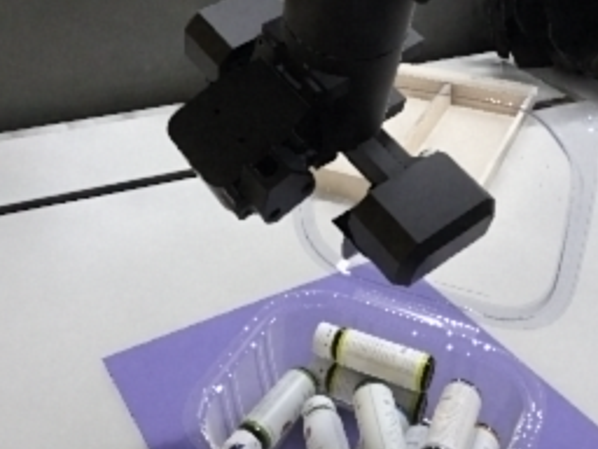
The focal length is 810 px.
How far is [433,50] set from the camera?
106.7 centimetres

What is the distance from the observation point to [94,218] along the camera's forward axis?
0.742 m

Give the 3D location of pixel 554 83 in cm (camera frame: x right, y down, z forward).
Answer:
(31.7, -17.8, 101.5)

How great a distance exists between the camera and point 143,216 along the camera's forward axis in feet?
2.449

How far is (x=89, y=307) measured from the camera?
637mm

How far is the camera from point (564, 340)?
617 millimetres

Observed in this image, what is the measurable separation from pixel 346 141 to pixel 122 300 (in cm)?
31.9

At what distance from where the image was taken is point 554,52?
1.104 m

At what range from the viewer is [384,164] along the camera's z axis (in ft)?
1.281

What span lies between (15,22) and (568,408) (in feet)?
2.098

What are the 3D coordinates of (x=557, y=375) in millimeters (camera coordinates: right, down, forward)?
(177, 102, 587)

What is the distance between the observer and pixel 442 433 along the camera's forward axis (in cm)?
48.0

